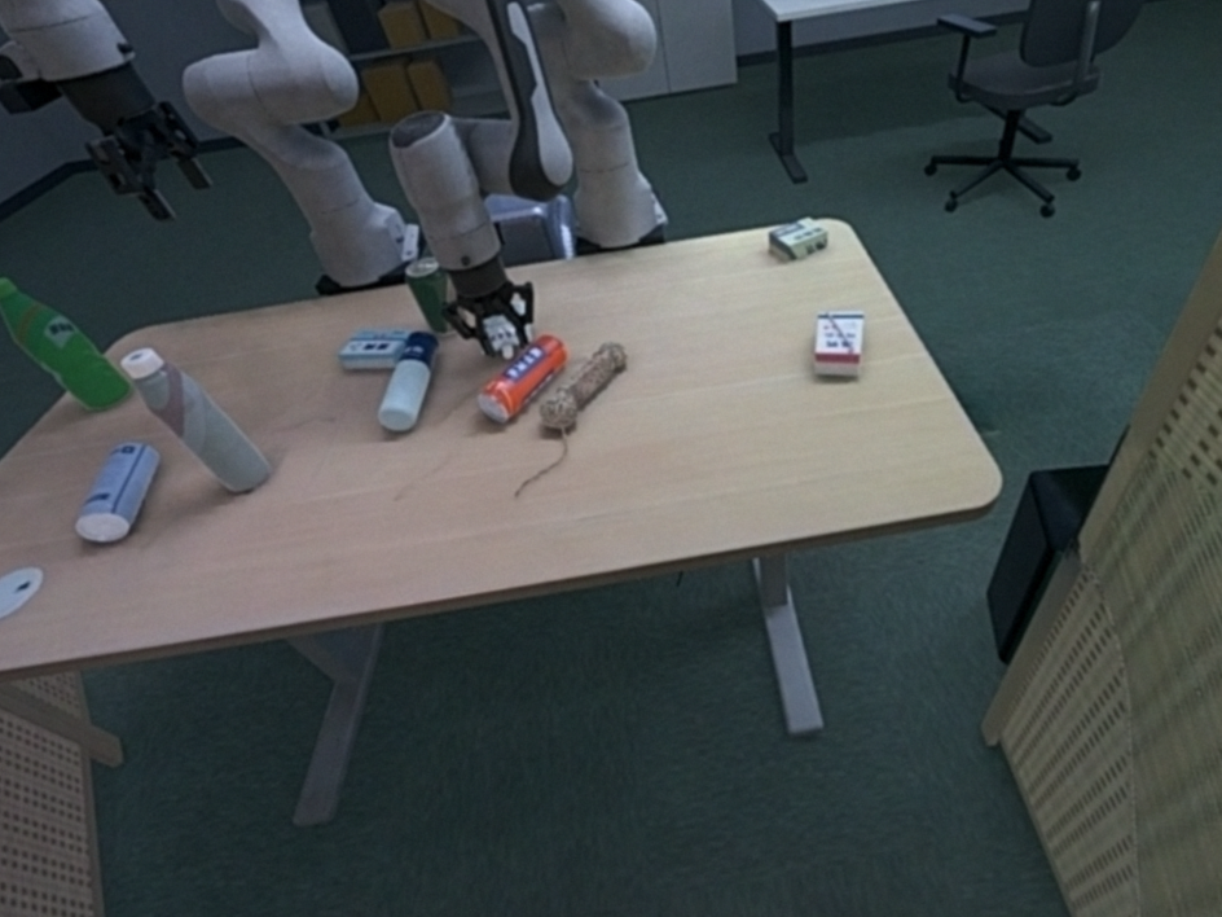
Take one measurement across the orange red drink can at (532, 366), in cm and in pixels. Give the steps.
Real span ≈ 14.9 cm
Edge pixels: (486, 413), (560, 339)
Span in the image = √((560 - 486)² + (413 - 339)²) = 105 px
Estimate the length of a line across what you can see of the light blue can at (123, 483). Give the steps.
Real span ≈ 13.5 cm
Edge pixels: (95, 540), (143, 444)
Span in the image = √((143 - 95)² + (540 - 444)²) = 107 px
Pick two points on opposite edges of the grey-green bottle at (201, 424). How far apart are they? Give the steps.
Real span ≈ 18.6 cm
Edge pixels: (150, 374), (259, 481)
Span in the image = √((259 - 150)² + (481 - 374)²) = 153 px
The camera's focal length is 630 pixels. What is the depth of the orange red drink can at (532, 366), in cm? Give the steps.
Distance = focal length · real span / span in the image = 630 · 14.9 / 105 = 89.4 cm
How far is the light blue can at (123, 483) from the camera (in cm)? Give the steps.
Distance = focal length · real span / span in the image = 630 · 13.5 / 107 = 79.5 cm
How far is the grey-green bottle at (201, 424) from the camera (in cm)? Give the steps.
Distance = focal length · real span / span in the image = 630 · 18.6 / 153 = 76.6 cm
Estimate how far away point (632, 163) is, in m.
1.13
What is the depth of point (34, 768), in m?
1.12
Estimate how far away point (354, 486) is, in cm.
81.9
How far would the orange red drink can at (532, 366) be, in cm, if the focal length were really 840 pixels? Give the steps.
Distance = focal length · real span / span in the image = 840 · 14.9 / 105 = 119.2 cm
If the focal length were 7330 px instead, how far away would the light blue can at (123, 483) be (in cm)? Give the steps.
Distance = focal length · real span / span in the image = 7330 · 13.5 / 107 = 924.8 cm
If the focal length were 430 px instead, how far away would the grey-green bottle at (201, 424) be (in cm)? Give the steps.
Distance = focal length · real span / span in the image = 430 · 18.6 / 153 = 52.3 cm
